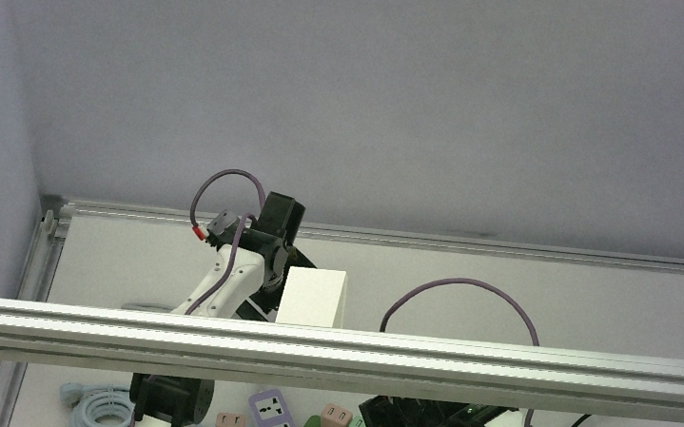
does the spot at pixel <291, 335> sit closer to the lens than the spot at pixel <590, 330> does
yes
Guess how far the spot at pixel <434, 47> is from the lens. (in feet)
9.3 ft
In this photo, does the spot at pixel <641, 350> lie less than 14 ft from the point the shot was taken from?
yes
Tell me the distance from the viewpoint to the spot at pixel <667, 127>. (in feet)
9.5 ft
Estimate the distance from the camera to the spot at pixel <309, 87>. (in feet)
9.6 ft
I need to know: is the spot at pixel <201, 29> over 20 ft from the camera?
no
